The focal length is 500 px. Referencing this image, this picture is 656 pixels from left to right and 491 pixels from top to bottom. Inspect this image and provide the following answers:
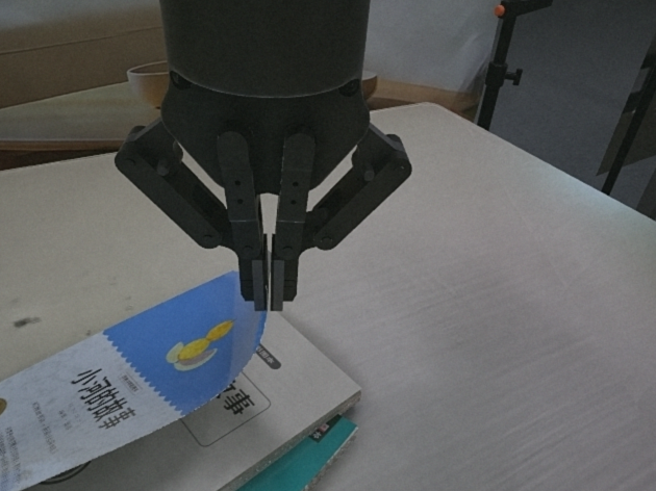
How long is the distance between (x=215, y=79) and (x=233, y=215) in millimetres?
68

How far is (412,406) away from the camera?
12.74 inches

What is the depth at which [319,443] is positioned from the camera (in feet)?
0.935

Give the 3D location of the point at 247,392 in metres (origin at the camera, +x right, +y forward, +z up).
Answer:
(-0.048, 0.299, -0.088)

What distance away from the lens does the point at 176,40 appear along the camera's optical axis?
0.165 meters

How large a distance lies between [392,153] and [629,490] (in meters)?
0.241

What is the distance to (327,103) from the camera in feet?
0.639

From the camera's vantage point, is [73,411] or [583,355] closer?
[73,411]

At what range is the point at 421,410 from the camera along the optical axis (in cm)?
32.1

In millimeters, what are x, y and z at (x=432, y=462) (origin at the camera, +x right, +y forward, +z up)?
(61, 293, -127)

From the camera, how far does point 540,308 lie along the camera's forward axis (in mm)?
407

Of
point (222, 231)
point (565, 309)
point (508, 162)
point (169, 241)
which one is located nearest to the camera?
point (222, 231)

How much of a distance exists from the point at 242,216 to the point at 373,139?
6.6 centimetres

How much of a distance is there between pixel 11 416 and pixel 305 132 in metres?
0.226

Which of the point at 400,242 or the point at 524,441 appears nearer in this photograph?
the point at 524,441

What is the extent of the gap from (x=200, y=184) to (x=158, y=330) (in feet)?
0.436

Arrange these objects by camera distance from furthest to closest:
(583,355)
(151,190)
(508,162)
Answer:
1. (508,162)
2. (583,355)
3. (151,190)

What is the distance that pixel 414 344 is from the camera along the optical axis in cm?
36.7

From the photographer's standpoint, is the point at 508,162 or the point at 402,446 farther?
the point at 508,162

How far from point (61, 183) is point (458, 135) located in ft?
1.625

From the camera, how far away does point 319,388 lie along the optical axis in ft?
1.000

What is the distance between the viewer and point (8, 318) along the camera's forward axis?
367 millimetres

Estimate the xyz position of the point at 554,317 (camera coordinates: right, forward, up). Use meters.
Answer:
(0.181, 0.398, -0.058)
